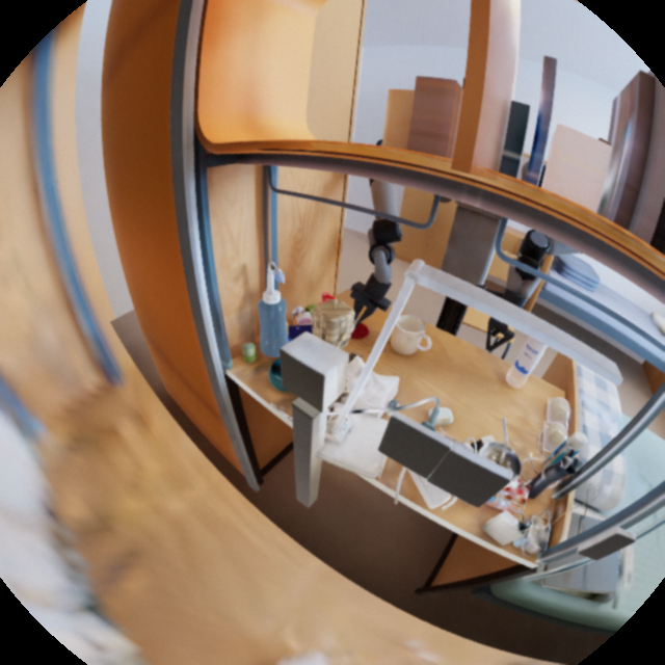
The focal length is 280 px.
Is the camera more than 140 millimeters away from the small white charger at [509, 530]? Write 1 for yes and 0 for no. 1
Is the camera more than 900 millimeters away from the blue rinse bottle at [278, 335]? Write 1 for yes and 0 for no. 0
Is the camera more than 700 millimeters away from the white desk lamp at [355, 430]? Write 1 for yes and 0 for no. 0
